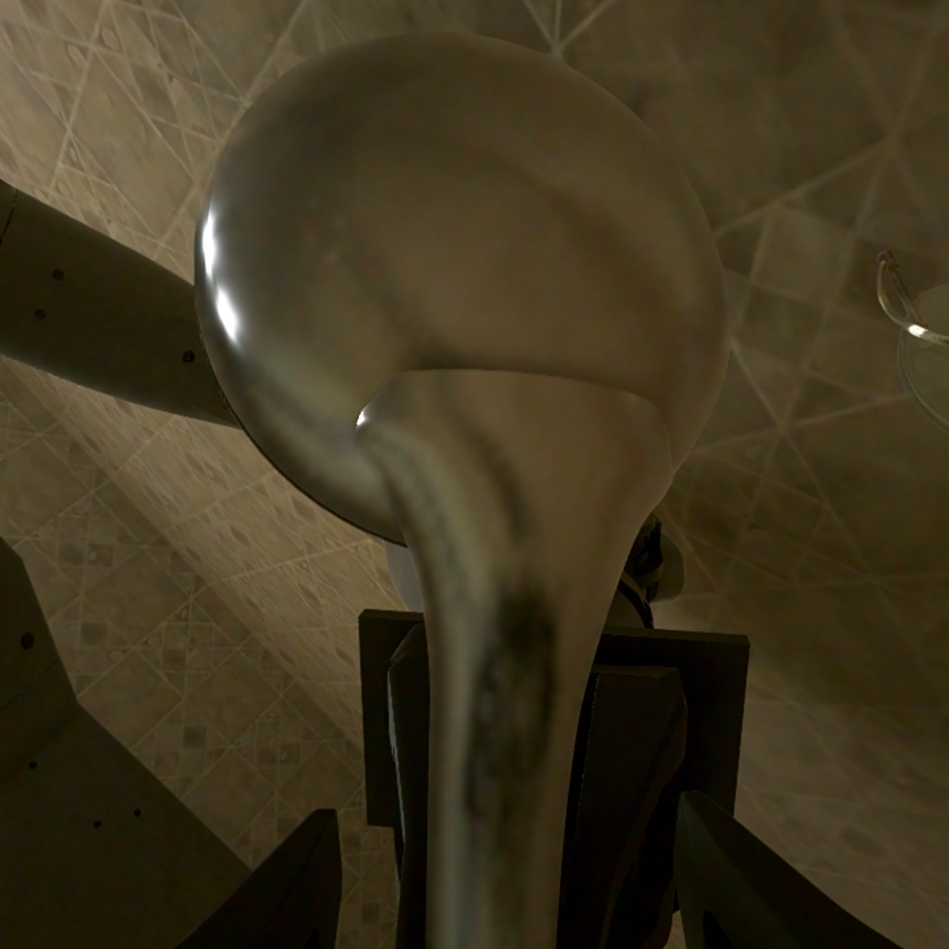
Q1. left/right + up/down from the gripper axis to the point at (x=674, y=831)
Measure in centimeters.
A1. Right: 4.0 cm, then down: 5.4 cm

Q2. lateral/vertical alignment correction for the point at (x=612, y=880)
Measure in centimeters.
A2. Right: 1.9 cm, then down: 3.0 cm

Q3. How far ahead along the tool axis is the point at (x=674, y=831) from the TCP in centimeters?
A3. 5.6 cm

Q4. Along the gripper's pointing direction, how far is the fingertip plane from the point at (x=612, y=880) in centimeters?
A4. 2.0 cm

